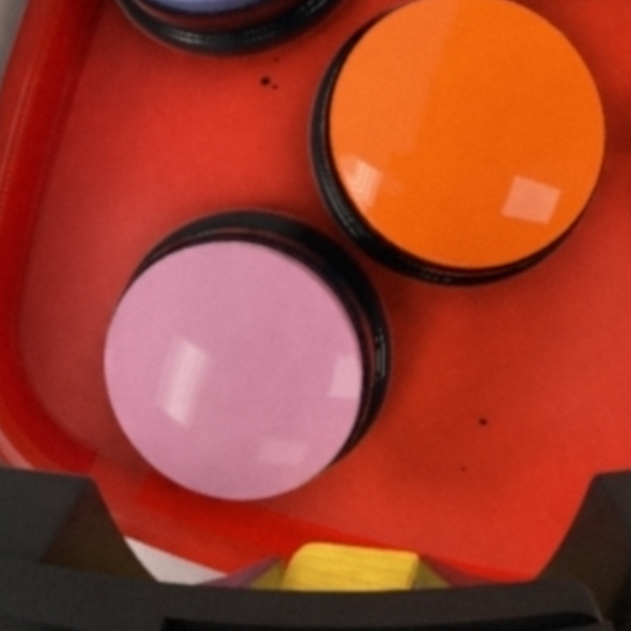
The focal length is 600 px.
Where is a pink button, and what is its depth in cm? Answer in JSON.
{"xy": [246, 323], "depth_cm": 14.7}
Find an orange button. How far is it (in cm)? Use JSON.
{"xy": [418, 146], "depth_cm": 14.0}
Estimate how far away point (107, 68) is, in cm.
18.1
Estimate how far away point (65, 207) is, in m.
0.186
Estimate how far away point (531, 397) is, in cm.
18.3
